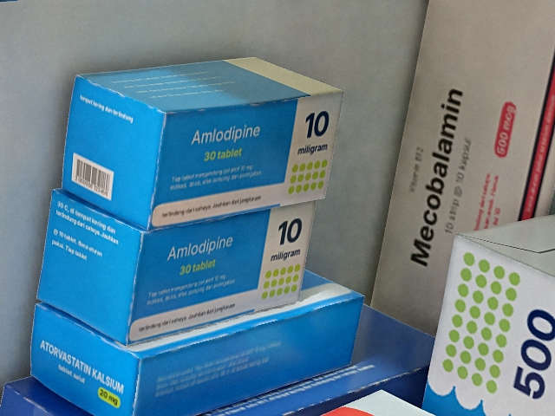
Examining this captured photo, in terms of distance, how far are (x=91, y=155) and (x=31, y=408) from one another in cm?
8.8

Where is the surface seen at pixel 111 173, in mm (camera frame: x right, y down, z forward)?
(-53, -11, 557)

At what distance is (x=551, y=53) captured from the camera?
26.26 inches

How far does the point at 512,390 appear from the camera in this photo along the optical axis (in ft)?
2.024

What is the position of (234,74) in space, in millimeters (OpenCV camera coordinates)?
(-15, -45, 596)

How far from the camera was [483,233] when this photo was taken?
632 mm

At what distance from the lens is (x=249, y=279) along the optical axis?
59.9 cm

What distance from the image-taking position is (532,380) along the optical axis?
0.610 meters

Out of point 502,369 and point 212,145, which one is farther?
point 502,369

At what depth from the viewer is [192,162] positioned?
0.554 metres

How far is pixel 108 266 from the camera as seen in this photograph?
0.562 meters

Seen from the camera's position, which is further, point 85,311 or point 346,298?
point 346,298

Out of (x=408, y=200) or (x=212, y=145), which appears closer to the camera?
(x=212, y=145)

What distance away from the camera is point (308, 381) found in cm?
63.2

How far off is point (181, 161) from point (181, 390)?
3.14 inches

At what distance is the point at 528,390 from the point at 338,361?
7.3 centimetres

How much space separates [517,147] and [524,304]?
94 millimetres

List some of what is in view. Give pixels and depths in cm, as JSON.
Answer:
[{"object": "small blue box", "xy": [173, 144], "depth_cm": 54.4}]
